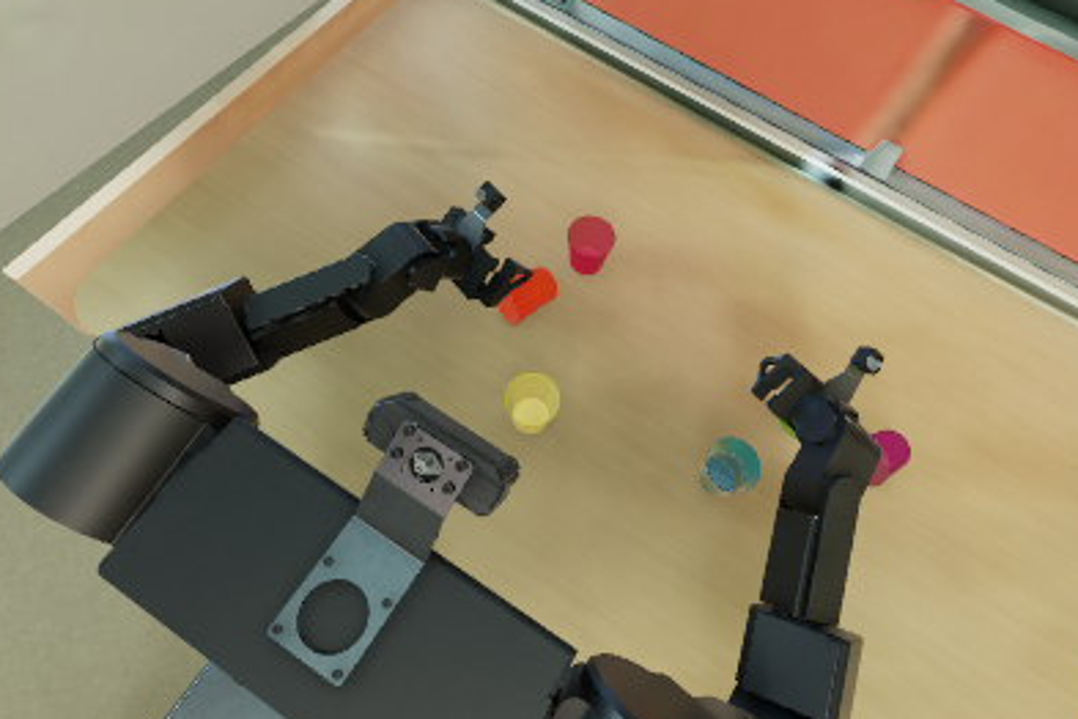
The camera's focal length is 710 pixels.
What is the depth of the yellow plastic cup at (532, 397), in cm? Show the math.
Actual span ≈ 8.8 cm
Endpoints: (532, 373), (532, 433)
Span in the image = 433 − 373 = 60 px
Depth = focal length × actual span ÷ span in the image = 710 × 8.8 ÷ 60 = 104.1 cm
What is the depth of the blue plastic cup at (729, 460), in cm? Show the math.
Actual span ≈ 8.1 cm
Endpoints: (729, 436), (729, 493)
Span in the image = 493 − 436 = 57 px
Depth = focal length × actual span ÷ span in the image = 710 × 8.1 ÷ 57 = 100.9 cm
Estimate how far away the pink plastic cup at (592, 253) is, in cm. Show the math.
Actual span ≈ 9.3 cm
Endpoints: (592, 216), (592, 274)
Span in the image = 274 − 216 = 58 px
Depth = focal length × actual span ÷ span in the image = 710 × 9.3 ÷ 58 = 113.8 cm
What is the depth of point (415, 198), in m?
1.21
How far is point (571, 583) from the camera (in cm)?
96.3
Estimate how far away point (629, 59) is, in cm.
136.3
